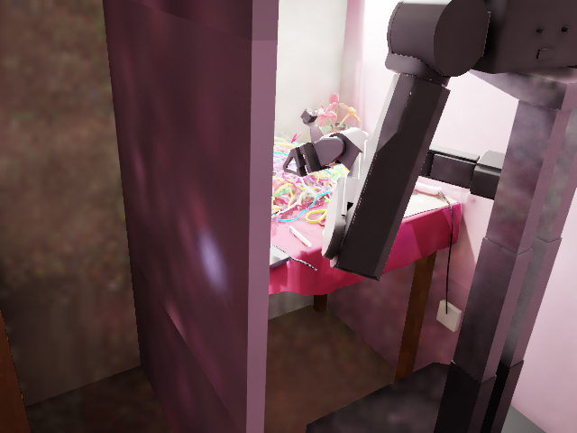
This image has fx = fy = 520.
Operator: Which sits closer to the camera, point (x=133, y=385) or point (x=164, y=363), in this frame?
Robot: point (x=164, y=363)
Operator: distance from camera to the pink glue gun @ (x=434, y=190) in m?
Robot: 1.53 m
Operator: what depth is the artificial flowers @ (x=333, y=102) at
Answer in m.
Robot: 1.75 m
